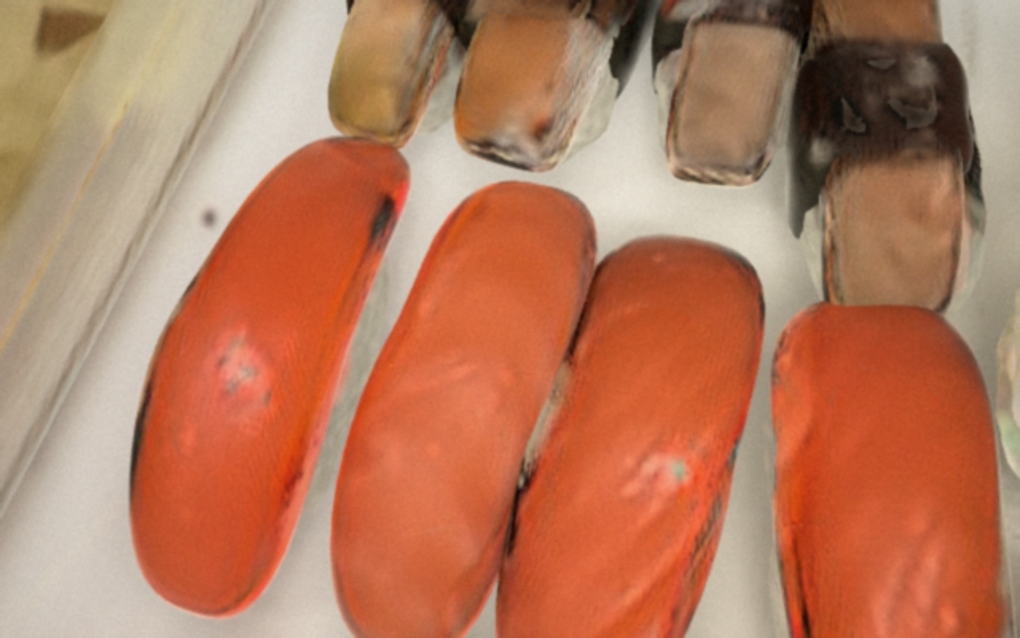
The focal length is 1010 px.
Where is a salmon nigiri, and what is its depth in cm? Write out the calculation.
Pixel: (273, 423)
Edges: (171, 605), (347, 135)
Size in the image = sqrt((347 - 171)**2 + (605 - 135)**2) = 502 px
Actual size ~ 6.8 cm
Distance = focal length * actual size / size in the image = 1010 * 6.8 / 502 = 13.7 cm
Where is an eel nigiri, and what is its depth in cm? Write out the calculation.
Pixel: (848, 209)
Edges: (787, 159), (983, 159)
Size in the image = 983 - 787 = 196 px
Actual size ~ 2.6 cm
Distance = focal length * actual size / size in the image = 1010 * 2.6 / 196 = 13.4 cm
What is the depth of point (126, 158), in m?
0.168
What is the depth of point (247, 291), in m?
0.131
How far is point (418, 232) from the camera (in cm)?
16.4
